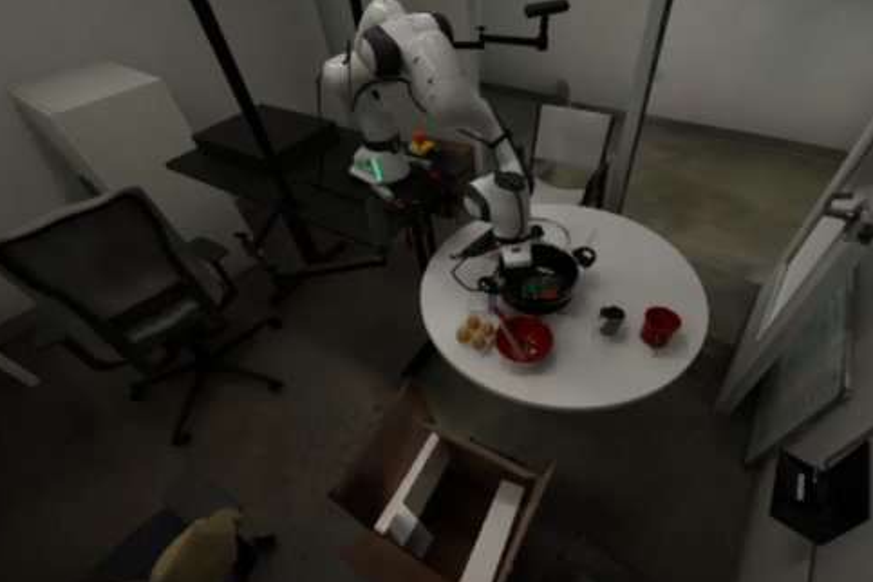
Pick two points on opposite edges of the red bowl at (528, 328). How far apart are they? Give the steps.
True span: about 15.9 cm
Opposite edges: (495, 340), (552, 340)
Span in the image = 552 - 495 = 57 px
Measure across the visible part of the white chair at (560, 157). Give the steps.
True span: about 47.3 cm
Opposite edges: (531, 153), (609, 164)
Span in the image = sqrt((609 - 531)^2 + (164 - 153)^2) = 79 px
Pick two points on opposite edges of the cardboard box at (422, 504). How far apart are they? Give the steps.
True span: about 35.3 cm
Opposite edges: (350, 461), (515, 559)
Span in the image = sqrt((515 - 350)^2 + (559 - 461)^2) = 192 px
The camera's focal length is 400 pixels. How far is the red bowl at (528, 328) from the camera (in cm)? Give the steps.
Distance = focal length * true span / span in the image = 400 * 15.9 / 57 = 111.6 cm
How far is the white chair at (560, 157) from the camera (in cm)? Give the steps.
Distance = focal length * true span / span in the image = 400 * 47.3 / 79 = 239.5 cm
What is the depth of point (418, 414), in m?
0.907
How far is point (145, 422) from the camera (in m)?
1.817
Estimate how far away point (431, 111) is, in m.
0.864
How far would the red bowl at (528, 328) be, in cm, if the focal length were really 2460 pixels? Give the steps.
Distance = focal length * true span / span in the image = 2460 * 15.9 / 57 = 686.2 cm
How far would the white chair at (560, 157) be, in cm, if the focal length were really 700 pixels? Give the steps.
Distance = focal length * true span / span in the image = 700 * 47.3 / 79 = 419.1 cm
